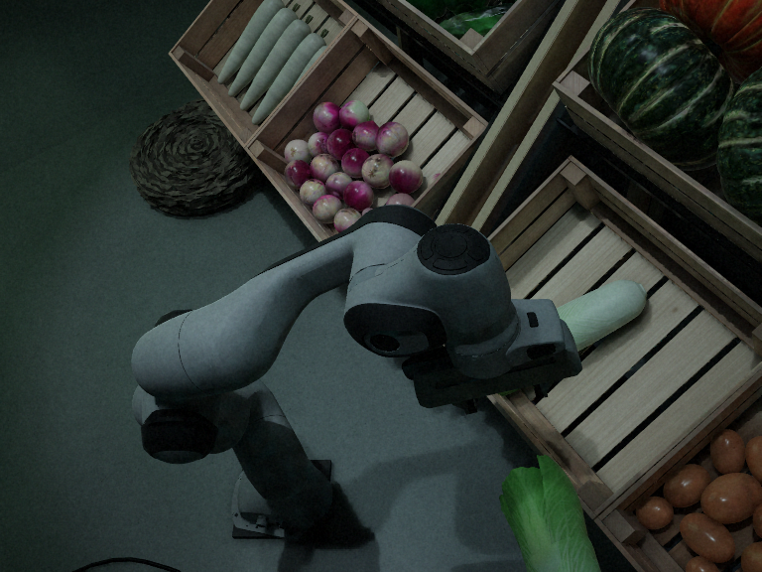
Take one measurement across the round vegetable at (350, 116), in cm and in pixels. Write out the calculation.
Actual size ~ 6.2 cm
Opposite edges: (341, 123), (365, 106)
Apparent size = sqrt((365 - 341)**2 + (123 - 106)**2) = 29 px
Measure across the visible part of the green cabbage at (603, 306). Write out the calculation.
Actual size ~ 7.2 cm
Opposite edges: (595, 289), (615, 329)
Apparent size = sqrt((615 - 595)**2 + (329 - 289)**2) = 45 px
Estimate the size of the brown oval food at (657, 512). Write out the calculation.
Actual size ~ 5.2 cm
Opposite edges: (636, 512), (673, 512)
Apparent size = 673 - 636 = 37 px
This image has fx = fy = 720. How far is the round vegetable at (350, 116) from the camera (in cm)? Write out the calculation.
Distance from the camera = focal length * actual size / apparent size = 720 * 6.2 / 29 = 153.9 cm
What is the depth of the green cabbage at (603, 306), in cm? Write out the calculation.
Distance from the camera = focal length * actual size / apparent size = 720 * 7.2 / 45 = 115.2 cm
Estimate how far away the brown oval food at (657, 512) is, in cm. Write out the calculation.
Distance from the camera = focal length * actual size / apparent size = 720 * 5.2 / 37 = 101.2 cm
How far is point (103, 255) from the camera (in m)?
2.107
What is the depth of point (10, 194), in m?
2.317
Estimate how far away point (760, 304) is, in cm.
164.8
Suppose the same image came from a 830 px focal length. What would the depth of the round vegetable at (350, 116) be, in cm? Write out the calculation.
Distance from the camera = focal length * actual size / apparent size = 830 * 6.2 / 29 = 177.4 cm
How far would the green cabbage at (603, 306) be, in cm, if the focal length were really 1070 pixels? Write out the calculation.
Distance from the camera = focal length * actual size / apparent size = 1070 * 7.2 / 45 = 171.2 cm
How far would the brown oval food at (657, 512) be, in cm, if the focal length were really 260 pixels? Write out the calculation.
Distance from the camera = focal length * actual size / apparent size = 260 * 5.2 / 37 = 36.5 cm
